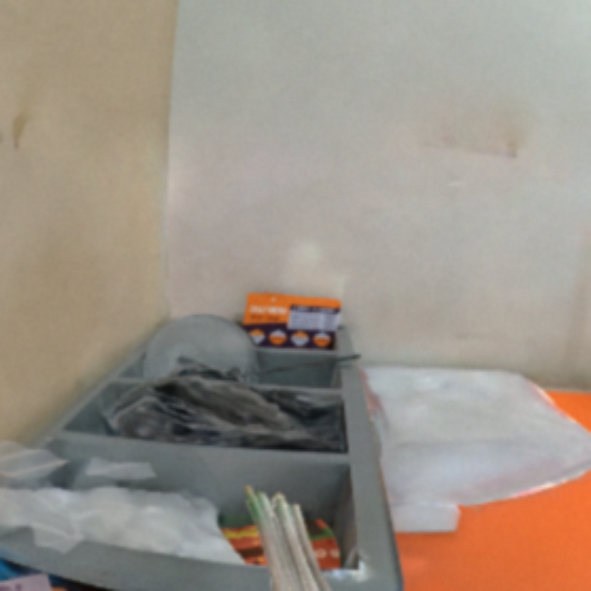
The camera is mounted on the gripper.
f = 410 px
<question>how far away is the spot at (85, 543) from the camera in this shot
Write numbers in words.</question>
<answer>Eighteen centimetres</answer>
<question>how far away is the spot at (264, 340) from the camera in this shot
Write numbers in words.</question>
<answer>Sixty centimetres</answer>
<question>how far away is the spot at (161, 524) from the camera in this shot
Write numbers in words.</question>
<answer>Twenty-two centimetres</answer>
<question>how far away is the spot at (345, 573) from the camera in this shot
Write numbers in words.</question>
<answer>Seventeen centimetres</answer>
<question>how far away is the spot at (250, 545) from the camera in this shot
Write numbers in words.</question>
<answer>Twenty-five centimetres</answer>
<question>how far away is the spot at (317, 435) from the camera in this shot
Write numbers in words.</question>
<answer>Thirty-four centimetres</answer>
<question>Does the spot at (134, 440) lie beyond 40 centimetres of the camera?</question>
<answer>No</answer>
